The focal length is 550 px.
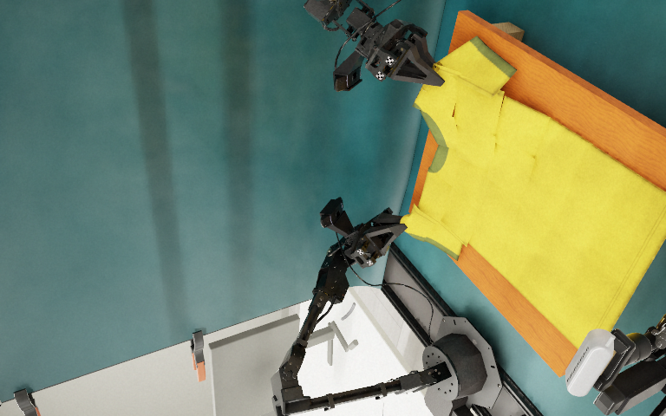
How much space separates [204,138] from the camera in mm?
1052

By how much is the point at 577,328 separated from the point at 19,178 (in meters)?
0.930

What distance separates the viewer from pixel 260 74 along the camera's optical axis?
102.8 centimetres

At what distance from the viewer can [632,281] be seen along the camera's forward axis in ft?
2.417

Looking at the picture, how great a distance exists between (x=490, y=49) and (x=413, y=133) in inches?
16.50

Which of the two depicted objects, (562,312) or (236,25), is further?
(236,25)

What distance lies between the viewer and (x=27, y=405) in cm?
122.0

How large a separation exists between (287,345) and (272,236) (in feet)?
2.407

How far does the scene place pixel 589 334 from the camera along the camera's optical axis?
0.578 m

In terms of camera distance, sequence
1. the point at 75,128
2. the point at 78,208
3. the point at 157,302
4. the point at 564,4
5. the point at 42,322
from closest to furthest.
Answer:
1. the point at 564,4
2. the point at 75,128
3. the point at 78,208
4. the point at 42,322
5. the point at 157,302

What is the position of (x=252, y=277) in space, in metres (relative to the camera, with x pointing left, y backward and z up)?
(0.196, -1.354, -0.171)

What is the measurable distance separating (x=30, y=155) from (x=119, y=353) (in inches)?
22.31

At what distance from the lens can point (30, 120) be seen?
34.67 inches

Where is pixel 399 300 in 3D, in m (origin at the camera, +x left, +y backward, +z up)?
(-0.183, -1.529, -0.255)

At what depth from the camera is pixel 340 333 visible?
201.2 centimetres

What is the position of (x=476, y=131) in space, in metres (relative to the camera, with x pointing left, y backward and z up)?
(-0.233, -0.901, 0.125)

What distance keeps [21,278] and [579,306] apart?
3.217 ft

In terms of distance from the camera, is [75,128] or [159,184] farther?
[159,184]

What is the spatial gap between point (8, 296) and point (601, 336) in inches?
40.08

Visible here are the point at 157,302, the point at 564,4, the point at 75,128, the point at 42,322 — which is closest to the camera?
the point at 564,4

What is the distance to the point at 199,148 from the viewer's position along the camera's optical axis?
3.480 feet

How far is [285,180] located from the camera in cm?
121.6

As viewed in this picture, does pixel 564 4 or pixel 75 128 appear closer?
pixel 564 4
